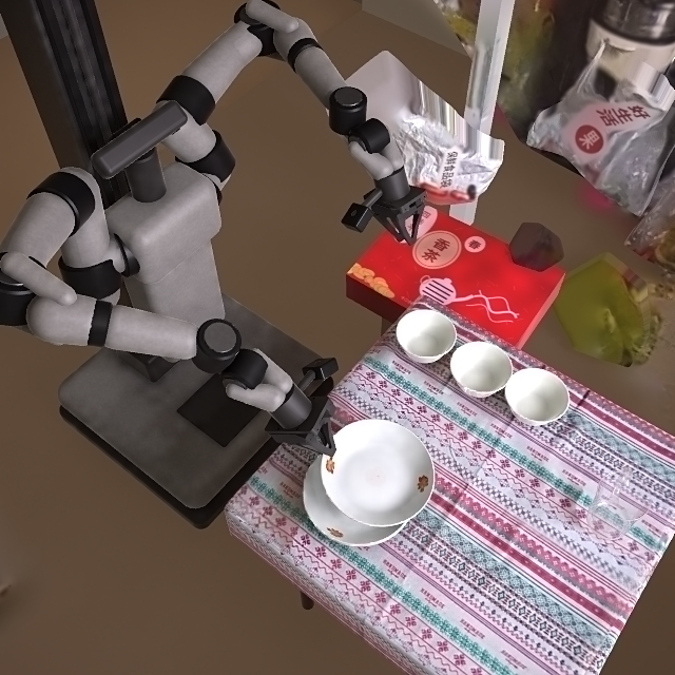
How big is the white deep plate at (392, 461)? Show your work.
Physical size ≈ 17.7 cm
Edge pixels: (320, 472), (434, 472)
Size in pixels = 434 − 320 = 114 px
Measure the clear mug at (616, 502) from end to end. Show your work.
Physical size ≈ 11.2 cm
Edge pixels: (590, 528), (641, 480)
Size in pixels = √((641 − 590)² + (528 − 480)²) = 70 px
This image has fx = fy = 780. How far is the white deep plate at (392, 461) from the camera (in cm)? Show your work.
Distance from the camera = focal length × physical size / size in pixels = 780 × 17.7 / 114 = 121.1 cm
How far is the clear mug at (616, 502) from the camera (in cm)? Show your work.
Distance from the camera = focal length × physical size / size in pixels = 780 × 11.2 / 70 = 124.8 cm
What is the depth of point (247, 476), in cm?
179.0
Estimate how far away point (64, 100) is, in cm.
121.8
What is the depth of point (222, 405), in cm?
177.4
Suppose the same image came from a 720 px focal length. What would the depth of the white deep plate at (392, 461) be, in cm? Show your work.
Distance from the camera = focal length × physical size / size in pixels = 720 × 17.7 / 114 = 111.8 cm
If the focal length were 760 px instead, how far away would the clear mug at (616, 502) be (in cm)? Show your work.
Distance from the camera = focal length × physical size / size in pixels = 760 × 11.2 / 70 = 121.6 cm
